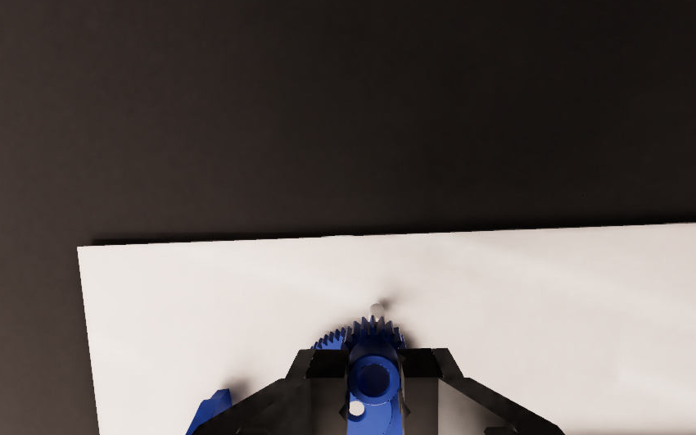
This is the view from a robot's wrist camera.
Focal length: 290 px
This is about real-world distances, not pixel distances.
Prompt: Could you work out the distance between point (192, 367) and point (508, 16)?
Response: ~238 millimetres

Prompt: So how far away from us is point (192, 367) in this picture?
Response: ~153 millimetres

Prompt: How much farther off is point (129, 187) than point (568, 278)?
Response: ~28 millimetres

Prompt: Between point (568, 278) and point (465, 3), how far is it?
Response: ~142 millimetres

Prompt: depth from camera for point (14, 434)
Response: ~172 millimetres

